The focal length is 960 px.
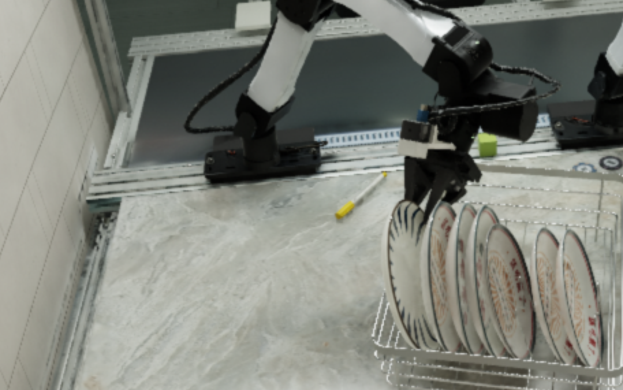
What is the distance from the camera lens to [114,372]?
1.32m

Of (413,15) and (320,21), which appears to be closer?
(413,15)

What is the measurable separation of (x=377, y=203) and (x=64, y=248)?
0.51m

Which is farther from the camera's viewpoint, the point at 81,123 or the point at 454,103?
the point at 81,123

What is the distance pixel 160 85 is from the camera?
1.98 metres

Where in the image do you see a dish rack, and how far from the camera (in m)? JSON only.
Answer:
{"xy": [487, 167], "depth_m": 1.430}

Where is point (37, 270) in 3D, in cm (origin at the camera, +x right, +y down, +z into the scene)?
(-40.1, 11.0, 142.6)

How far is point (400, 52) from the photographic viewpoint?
1.99 metres

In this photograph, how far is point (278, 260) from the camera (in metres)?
1.48

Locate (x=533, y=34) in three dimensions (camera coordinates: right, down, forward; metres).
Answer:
(0.467, -0.337, 1.998)

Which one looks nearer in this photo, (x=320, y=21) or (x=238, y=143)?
(x=320, y=21)

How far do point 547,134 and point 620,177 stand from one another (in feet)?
1.04

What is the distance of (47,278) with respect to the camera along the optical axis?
146.4cm

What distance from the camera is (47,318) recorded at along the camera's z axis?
4.727 feet

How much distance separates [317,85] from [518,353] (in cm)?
85.9

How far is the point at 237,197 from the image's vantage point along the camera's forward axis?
1625mm

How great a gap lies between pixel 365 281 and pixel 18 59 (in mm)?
611

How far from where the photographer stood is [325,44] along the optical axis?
6.741 feet
